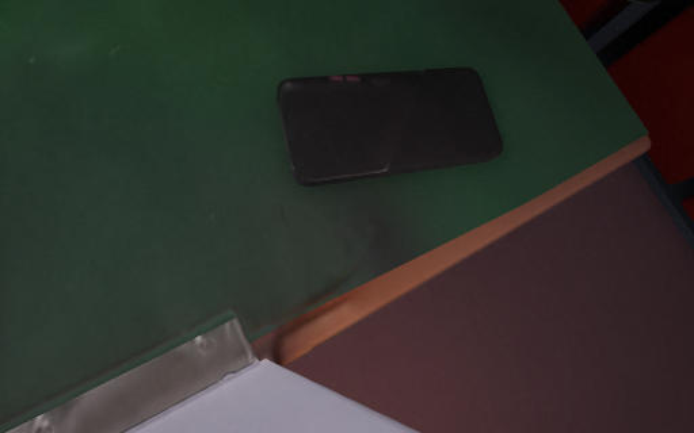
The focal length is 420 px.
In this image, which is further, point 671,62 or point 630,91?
point 630,91

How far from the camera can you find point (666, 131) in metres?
1.184

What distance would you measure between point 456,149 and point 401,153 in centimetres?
4.4

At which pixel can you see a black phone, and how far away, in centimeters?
(358, 133), 29.6 centimeters

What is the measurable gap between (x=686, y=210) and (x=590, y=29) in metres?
0.639

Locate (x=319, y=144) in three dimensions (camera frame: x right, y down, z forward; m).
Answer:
(-0.019, -0.050, 0.286)

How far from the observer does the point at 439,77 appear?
0.327 m

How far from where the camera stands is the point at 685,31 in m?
1.049

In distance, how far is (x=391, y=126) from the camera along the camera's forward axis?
0.304m

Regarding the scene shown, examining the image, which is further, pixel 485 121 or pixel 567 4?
pixel 567 4

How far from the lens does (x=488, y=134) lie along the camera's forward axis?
0.323 metres

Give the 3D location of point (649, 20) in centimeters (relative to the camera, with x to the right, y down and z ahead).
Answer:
(104.3, -67.4, 144.2)

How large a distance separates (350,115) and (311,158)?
46 mm

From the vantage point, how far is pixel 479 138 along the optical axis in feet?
1.049

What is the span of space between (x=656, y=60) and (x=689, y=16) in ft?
0.399

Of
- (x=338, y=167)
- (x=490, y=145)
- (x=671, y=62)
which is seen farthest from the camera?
(x=671, y=62)

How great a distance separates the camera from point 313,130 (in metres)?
0.288

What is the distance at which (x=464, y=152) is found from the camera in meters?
0.313
